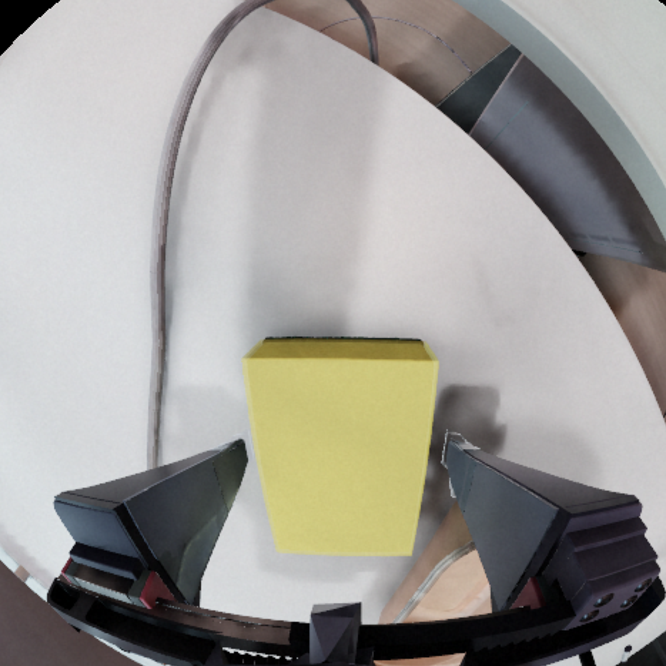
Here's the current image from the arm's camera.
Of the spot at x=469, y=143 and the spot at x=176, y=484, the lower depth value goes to the spot at x=176, y=484.
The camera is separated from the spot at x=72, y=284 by 14.9 cm.
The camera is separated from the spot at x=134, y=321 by 15.1 cm.
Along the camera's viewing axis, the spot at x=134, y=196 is 13.6 cm out.
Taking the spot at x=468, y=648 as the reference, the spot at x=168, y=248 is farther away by 10.1 cm.
